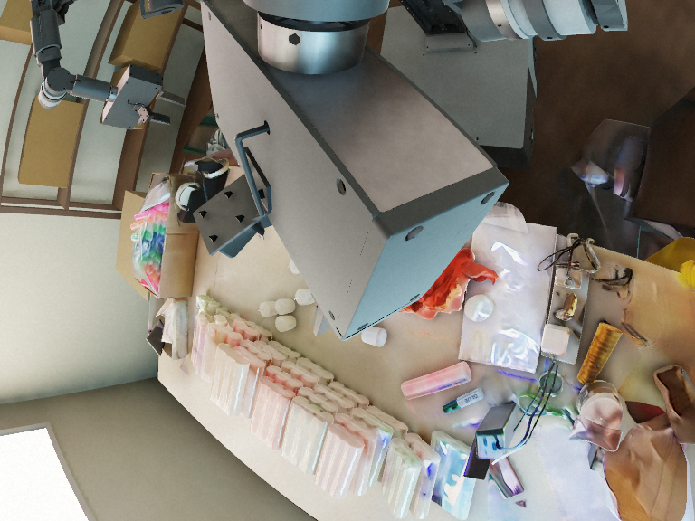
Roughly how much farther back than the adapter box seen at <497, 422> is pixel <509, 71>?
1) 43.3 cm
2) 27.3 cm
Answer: 1) 43.3 cm
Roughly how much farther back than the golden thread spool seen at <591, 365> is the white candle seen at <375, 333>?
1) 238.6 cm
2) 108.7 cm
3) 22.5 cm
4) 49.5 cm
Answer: 3) 22.5 cm
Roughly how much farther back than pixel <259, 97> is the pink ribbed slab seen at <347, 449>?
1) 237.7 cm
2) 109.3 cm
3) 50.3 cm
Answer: 3) 50.3 cm
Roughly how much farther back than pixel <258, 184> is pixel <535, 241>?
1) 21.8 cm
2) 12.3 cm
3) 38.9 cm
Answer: 3) 38.9 cm
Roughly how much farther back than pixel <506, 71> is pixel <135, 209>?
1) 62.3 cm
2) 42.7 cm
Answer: 1) 62.3 cm
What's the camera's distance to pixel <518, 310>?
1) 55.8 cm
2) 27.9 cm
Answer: 1) 55.8 cm
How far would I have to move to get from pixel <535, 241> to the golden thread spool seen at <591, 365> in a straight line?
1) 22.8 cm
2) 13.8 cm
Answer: 1) 22.8 cm
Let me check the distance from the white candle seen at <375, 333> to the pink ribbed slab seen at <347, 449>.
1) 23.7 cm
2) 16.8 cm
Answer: 1) 23.7 cm
